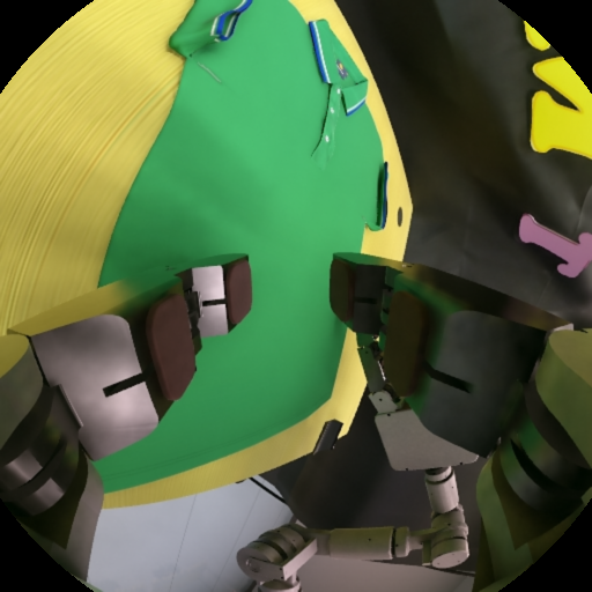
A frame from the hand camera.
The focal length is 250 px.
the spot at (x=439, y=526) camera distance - 9.4 inches
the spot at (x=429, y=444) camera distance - 11.5 inches
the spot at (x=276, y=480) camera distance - 47.4 inches
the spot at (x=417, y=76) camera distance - 14.0 inches
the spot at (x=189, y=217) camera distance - 6.3 inches
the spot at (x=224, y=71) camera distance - 5.5 inches
